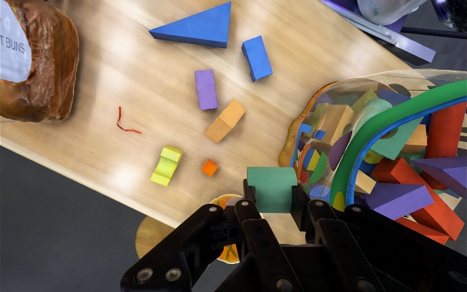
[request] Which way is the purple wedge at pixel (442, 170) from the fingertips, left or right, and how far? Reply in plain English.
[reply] The arm's lateral step to align the jaws with the purple wedge at pixel (442, 170) is 235 mm right.
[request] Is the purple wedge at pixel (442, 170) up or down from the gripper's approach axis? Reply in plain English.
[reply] In the end effector's frame, pointing straight at the purple wedge at pixel (442, 170) requires the gripper to move down.
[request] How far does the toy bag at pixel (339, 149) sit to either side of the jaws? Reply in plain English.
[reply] For the fingers to line up with the toy bag at pixel (339, 149), the hand should shift 121 mm right.
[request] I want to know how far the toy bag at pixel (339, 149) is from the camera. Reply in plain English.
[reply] Looking through the camera, the toy bag at pixel (339, 149) is about 289 mm away.
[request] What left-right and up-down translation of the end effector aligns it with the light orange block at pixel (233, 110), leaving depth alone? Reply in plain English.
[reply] Pointing the fingers straight at the light orange block at pixel (233, 110) calls for a shift of 25 mm left and 40 mm up.
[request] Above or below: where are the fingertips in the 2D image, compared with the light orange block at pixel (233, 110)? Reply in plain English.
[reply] The fingertips appear below the light orange block at pixel (233, 110) in the 2D image.
